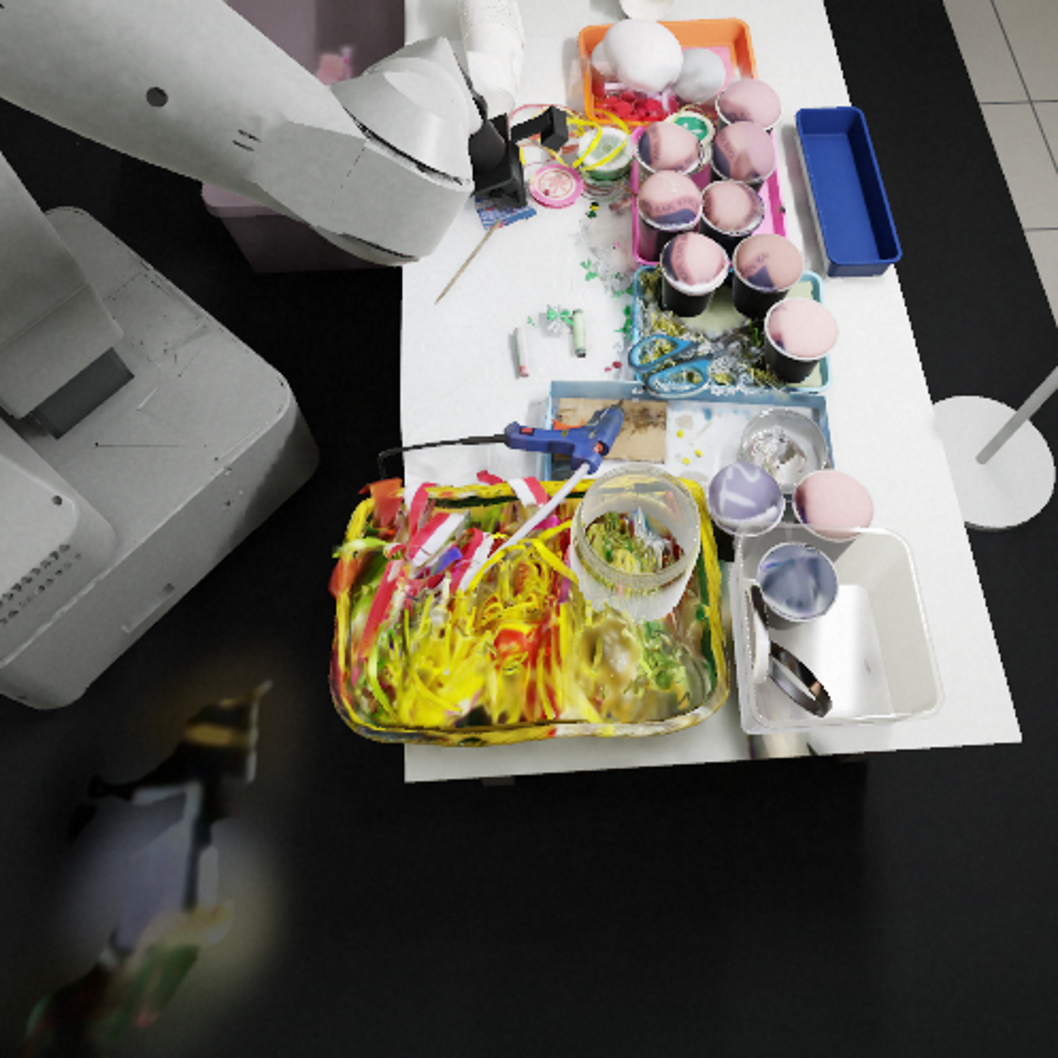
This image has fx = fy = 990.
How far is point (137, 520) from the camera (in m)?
1.197
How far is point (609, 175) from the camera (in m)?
1.252
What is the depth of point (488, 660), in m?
0.916
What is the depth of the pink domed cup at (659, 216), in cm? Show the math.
True span ~ 7.0 cm
Edges: (638, 216), (700, 216)
Apparent span = 700 - 638 = 62 px
Depth = focal length * true span / apparent span = 990 * 7.0 / 62 = 111.8 cm
